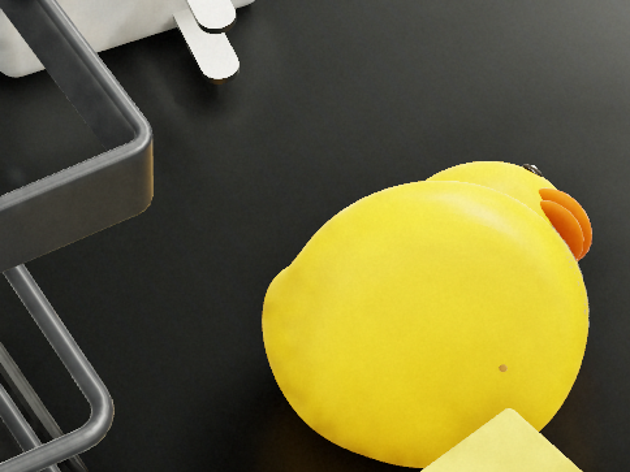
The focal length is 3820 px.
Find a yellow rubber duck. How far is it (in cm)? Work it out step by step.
Pixel: (492, 256)
Opposite edges: (272, 370), (581, 271)
Apparent span = √((581 − 272)² + (370 − 271)²) = 324 px
Real span ≈ 4.9 cm
Depth = focal length × real span ÷ apparent span = 3820 × 4.9 ÷ 324 = 57.8 cm
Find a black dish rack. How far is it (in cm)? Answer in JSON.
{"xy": [43, 204], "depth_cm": 46.4}
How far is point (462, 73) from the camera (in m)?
0.64
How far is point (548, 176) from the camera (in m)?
0.63
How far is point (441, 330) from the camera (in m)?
0.57
